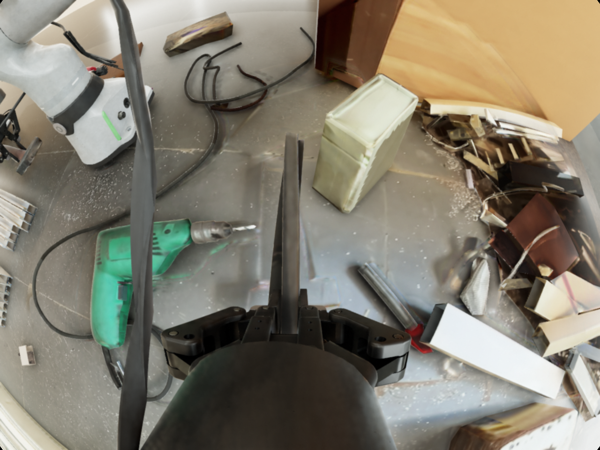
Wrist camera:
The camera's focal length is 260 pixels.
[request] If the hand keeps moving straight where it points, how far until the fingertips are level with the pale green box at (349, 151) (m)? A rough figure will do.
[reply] 0.07 meters.
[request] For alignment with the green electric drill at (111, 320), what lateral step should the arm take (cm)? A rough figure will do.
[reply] 26 centimeters to the left.
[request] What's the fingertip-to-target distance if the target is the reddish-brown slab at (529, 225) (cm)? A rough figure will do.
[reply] 43 centimeters.
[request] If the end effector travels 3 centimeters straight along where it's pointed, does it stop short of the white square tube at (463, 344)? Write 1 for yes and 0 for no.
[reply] 1
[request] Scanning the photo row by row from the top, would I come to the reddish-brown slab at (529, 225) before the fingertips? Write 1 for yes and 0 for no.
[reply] 1.
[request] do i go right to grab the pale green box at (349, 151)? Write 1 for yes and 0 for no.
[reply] 1
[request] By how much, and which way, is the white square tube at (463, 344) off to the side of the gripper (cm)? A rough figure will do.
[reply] 23 centimeters to the right.
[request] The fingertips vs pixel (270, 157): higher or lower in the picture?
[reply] Lower.
